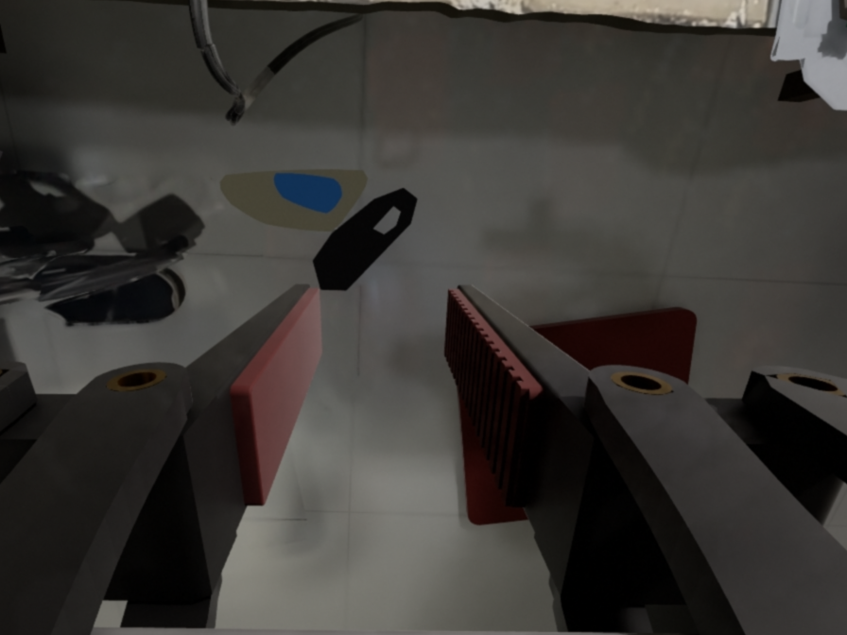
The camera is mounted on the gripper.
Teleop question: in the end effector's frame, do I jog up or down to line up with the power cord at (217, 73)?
up
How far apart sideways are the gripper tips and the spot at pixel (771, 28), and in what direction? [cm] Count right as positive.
20.1
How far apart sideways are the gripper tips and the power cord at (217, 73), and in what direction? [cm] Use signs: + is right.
-8.8
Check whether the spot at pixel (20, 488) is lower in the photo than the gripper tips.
yes
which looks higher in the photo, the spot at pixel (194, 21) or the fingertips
the spot at pixel (194, 21)
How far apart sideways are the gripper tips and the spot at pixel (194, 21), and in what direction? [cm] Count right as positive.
-9.2
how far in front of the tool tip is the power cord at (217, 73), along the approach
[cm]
13.4
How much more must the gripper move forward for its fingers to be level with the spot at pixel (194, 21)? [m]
0.121
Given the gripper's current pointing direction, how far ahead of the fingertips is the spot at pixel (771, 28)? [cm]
13.6
